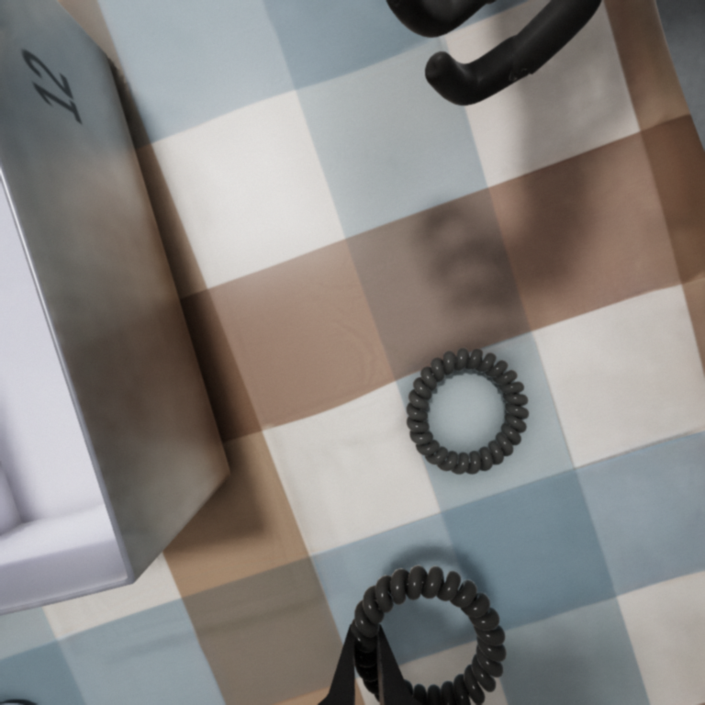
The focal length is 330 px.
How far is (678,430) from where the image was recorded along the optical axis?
0.480ft

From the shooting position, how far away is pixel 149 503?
9.5 cm

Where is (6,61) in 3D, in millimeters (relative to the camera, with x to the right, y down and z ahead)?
(-91, -76, 86)

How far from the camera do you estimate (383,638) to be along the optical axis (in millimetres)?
108

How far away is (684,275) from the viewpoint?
0.456ft

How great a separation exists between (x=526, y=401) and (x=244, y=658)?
178 millimetres

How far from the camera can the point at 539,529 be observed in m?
0.151

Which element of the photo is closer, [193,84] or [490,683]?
[490,683]

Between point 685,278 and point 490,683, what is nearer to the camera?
point 490,683

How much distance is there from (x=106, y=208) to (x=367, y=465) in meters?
0.140

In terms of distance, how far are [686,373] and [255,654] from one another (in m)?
0.236

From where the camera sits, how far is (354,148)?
13.9 centimetres

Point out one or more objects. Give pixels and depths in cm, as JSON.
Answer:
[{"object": "black coil hair tie", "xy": [430, 588], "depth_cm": 10.6}]

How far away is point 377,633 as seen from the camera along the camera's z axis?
0.359ft

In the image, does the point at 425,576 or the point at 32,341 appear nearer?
the point at 425,576

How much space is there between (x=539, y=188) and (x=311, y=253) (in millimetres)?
101

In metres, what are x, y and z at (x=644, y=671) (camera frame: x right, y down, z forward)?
(0.139, 0.151, 0.155)

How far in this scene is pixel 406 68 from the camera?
5.39 inches
